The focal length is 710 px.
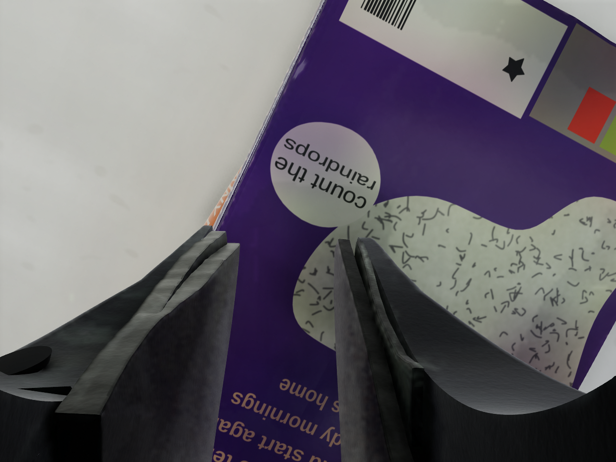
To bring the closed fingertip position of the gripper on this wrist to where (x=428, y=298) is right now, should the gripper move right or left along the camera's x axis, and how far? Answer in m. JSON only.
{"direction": "right", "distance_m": 0.021}

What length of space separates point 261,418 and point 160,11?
13.9 cm

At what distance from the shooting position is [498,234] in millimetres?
219

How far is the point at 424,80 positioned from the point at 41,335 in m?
0.161

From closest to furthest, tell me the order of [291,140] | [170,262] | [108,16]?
[170,262]
[291,140]
[108,16]

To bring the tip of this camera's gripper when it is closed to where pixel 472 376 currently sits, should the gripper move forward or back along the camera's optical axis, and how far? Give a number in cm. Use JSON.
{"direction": "back", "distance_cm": 6.2}

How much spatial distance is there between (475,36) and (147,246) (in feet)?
0.433

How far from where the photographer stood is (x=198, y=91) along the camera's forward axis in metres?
0.247

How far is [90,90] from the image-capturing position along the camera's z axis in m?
0.242

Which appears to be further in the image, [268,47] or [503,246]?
[268,47]

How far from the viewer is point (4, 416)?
0.146 ft

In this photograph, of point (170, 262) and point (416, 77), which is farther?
point (416, 77)

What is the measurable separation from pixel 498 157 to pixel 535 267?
0.037 meters

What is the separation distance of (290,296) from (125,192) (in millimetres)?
77

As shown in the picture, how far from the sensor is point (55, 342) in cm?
8.6

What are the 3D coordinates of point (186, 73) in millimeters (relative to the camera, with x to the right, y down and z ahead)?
(-42, -54, 246)

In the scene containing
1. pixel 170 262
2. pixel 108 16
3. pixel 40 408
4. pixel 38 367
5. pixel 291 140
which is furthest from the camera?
pixel 108 16

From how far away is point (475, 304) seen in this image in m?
0.222

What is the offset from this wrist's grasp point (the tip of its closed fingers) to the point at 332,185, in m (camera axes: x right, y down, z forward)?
(0.009, -0.012, 0.066)

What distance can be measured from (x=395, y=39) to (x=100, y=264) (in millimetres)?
129

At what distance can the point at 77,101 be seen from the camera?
242mm

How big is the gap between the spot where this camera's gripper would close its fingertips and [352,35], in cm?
8.2

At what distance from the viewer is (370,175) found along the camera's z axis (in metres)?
0.210

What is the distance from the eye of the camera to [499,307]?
223mm

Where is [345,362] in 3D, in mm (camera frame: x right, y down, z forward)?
(7, 23, 126)

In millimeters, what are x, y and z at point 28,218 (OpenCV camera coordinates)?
(-97, -4, 247)

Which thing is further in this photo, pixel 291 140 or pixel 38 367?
pixel 291 140
